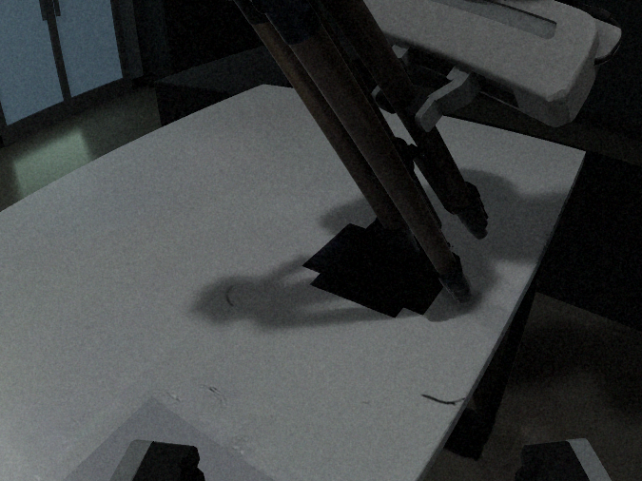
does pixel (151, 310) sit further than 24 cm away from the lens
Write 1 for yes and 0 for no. 1
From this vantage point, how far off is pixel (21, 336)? Pixel (21, 336) sits about 47.7 cm away.
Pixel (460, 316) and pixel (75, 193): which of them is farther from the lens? Probably pixel (75, 193).
